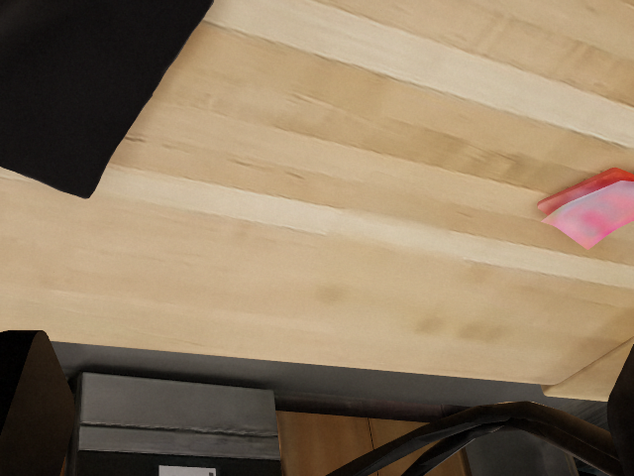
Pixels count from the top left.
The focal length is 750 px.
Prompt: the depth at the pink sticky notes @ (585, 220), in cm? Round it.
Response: 50 centimeters.

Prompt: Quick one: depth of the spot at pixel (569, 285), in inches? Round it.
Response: 23 inches.

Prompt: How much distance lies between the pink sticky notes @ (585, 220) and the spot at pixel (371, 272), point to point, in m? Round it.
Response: 0.15 meters.

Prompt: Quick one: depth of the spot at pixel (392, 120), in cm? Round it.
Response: 40 centimeters.

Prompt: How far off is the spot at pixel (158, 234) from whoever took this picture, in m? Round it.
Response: 0.45 meters.

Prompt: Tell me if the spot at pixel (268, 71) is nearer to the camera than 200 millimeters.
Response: No.

